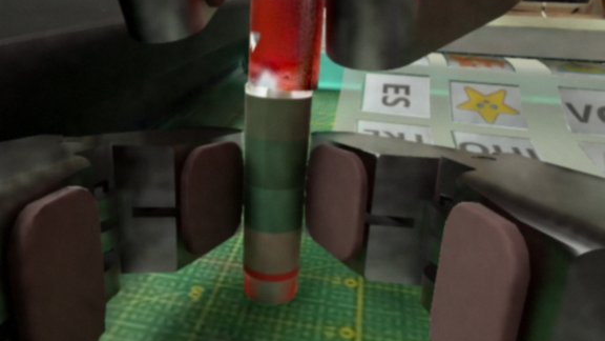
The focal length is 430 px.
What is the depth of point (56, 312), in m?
0.063
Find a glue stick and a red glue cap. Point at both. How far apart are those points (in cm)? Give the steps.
Glue stick: pixel (278, 181), depth ≈ 12.5 cm
Red glue cap: pixel (292, 44), depth ≈ 11.1 cm
Offset in the image plane ≈ 3.4 cm
Depth offset = 12.5 − 11.1 = 1.4 cm
Total distance = √(offset in the image plane² + depth offset²) = √(3.4² + 1.4²) = 3.7 cm
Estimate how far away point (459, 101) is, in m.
0.312
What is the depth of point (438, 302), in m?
0.077
